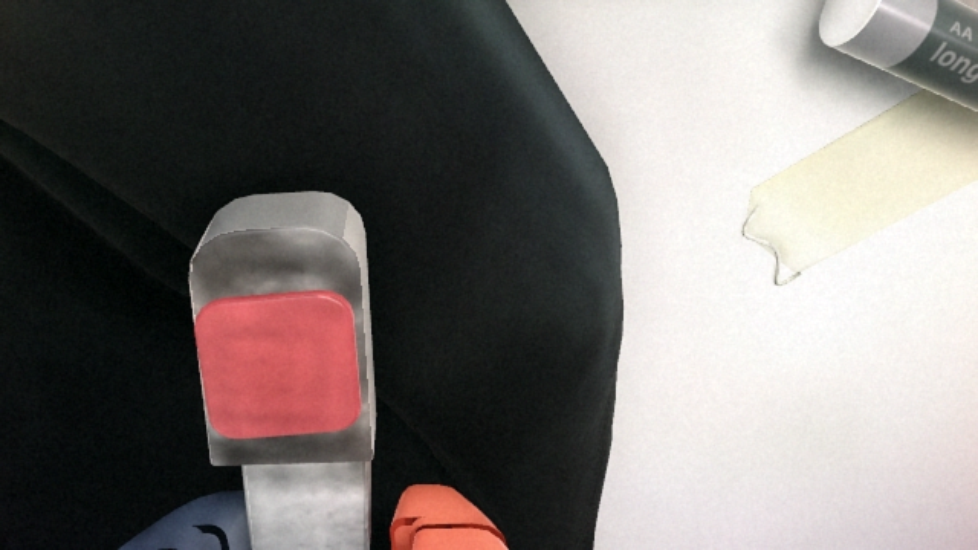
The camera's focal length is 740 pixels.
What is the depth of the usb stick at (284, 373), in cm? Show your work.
Physical size ≈ 1.4 cm
Endpoints: (200, 378), (372, 368)
Size in the image = √((372 - 200)² + (378 - 368)²) = 172 px
Depth = focal length · physical size / size in the image = 740 · 1.4 / 172 = 6.0 cm
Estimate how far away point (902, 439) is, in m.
0.199
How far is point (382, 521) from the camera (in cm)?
16.8
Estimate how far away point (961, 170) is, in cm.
14.8
